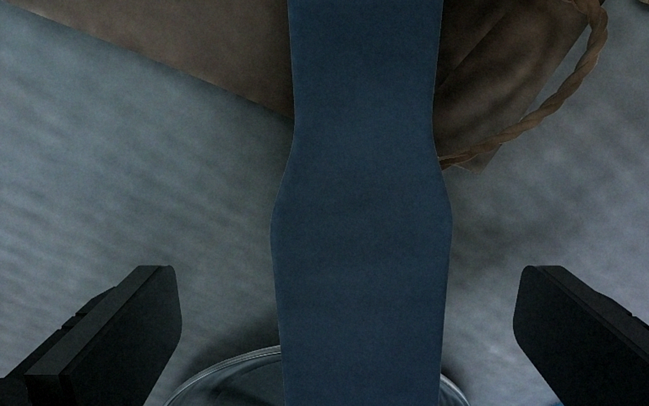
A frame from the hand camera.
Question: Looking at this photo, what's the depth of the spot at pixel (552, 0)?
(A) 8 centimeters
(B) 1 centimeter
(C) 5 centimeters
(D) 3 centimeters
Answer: A

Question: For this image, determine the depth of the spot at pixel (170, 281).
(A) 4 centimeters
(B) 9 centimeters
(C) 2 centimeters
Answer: B

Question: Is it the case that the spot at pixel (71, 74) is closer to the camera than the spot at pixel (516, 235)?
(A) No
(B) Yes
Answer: B

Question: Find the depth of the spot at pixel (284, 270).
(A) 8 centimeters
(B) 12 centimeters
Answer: A

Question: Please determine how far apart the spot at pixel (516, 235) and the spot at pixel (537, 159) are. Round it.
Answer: 3 centimeters.

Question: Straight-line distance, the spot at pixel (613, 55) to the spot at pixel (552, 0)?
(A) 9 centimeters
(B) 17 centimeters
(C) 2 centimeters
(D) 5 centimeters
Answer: C

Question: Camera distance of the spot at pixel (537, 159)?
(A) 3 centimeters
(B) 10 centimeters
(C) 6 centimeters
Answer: B

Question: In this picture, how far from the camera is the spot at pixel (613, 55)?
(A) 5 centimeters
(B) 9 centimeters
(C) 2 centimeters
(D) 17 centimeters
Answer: B

